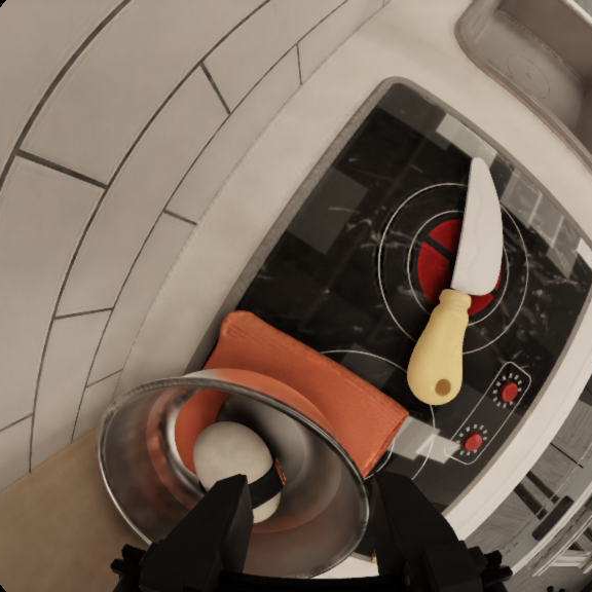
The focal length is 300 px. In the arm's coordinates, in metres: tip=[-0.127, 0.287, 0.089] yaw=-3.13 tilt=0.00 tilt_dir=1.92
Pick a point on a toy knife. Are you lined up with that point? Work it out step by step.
Toy knife: pixel (477, 278)
Going straight down, the gripper lands at: (314, 430)
Gap right in the image ~ 0.082 m
Gap up in the image ~ 0.076 m
Image right, in the arm's axes = (cos(yaw), sin(yaw)) = (cos(-3.13), sin(-3.13)) = (-1.000, -0.012)
Image up, in the arm's axes = (-sin(yaw), cos(yaw)) = (0.012, -1.000)
Move = gap right * image right + gap up * image up = 0.082 * (-1.000, -0.012) + 0.076 * (0.012, -1.000) = (-0.081, -0.077) m
New position = tip + move = (-0.127, 0.287) + (-0.081, -0.077) = (-0.208, 0.210) m
Distance to move = sqrt((-0.081)**2 + (-0.077)**2) = 0.112 m
Lined up (within 0.02 m)? 0.112 >= 0.02, so no
